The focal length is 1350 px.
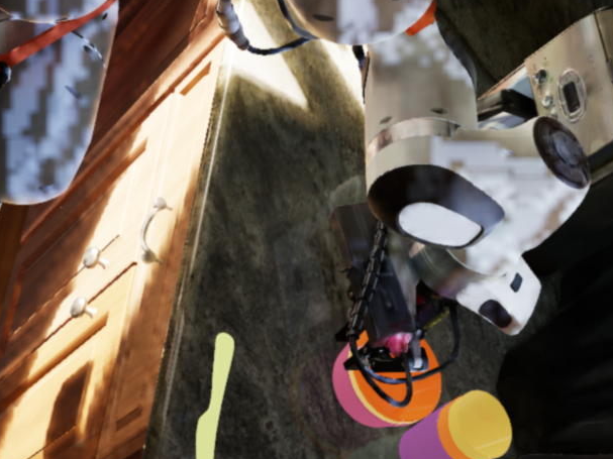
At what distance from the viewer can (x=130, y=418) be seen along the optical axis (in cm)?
150.6

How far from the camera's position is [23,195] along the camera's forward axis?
105.5 cm

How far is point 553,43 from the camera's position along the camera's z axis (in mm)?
1552

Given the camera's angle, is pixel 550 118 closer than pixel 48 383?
Yes

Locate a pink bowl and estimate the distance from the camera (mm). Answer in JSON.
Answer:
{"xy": [342, 393], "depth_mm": 1490}

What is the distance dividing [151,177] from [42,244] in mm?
428

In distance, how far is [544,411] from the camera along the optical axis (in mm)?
1670

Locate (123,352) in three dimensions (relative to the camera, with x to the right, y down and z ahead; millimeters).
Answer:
(-217, 146, 1595)

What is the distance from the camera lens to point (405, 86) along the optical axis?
44.12 inches

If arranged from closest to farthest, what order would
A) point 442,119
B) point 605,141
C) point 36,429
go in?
1. point 442,119
2. point 605,141
3. point 36,429

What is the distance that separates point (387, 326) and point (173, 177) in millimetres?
615

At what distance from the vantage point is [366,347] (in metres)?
1.306

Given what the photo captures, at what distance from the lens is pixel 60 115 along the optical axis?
41.14 inches

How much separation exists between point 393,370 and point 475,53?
29.76 inches

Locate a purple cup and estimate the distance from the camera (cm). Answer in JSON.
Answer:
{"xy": [414, 455], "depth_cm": 150.0}

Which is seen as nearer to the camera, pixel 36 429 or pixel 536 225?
pixel 536 225

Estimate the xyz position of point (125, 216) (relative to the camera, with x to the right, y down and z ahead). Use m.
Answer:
(-0.244, -0.018, 1.815)

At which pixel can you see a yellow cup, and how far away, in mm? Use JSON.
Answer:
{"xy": [483, 435], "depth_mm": 1504}

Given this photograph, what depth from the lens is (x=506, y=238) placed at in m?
1.128

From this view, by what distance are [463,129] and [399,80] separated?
0.241 feet

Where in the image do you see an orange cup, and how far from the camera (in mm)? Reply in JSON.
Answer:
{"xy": [443, 424], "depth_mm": 1456}

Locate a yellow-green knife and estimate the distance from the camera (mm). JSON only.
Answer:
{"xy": [221, 373], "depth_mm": 1429}
